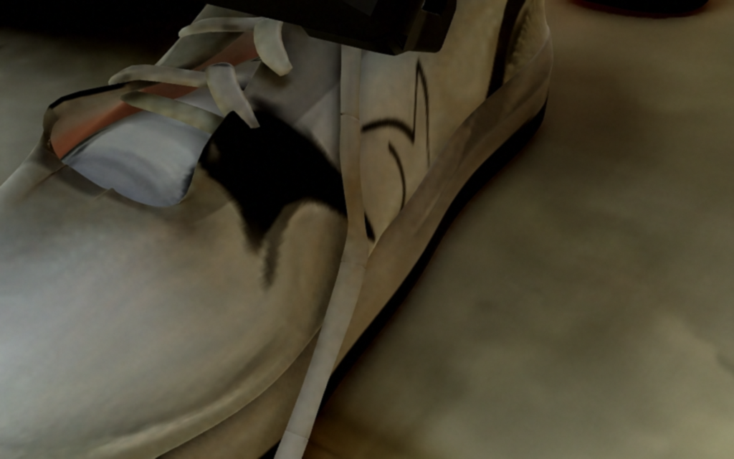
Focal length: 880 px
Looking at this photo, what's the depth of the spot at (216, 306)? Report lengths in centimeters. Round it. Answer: 19 cm
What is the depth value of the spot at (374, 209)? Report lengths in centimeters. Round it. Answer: 23 cm
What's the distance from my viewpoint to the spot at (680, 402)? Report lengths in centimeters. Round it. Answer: 24 cm
